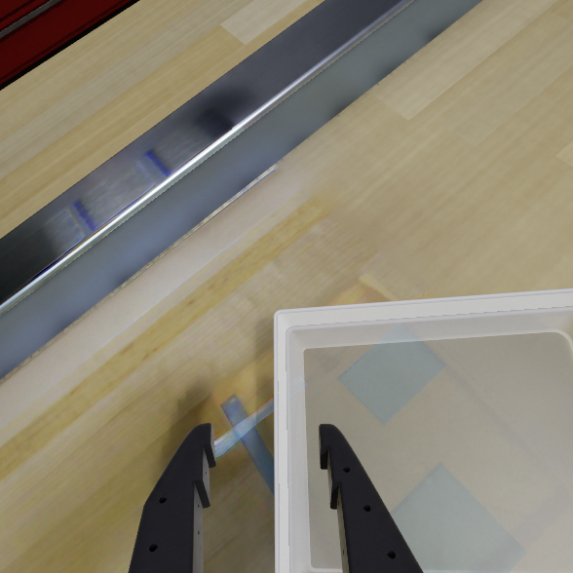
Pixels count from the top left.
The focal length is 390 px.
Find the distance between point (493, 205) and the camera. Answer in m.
about 0.248 m
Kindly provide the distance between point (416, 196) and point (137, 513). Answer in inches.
about 10.0 in
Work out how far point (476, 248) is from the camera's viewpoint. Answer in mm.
about 239 mm
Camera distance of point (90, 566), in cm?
about 21.2 cm
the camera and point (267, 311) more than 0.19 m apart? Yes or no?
yes
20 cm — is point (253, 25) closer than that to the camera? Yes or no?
no
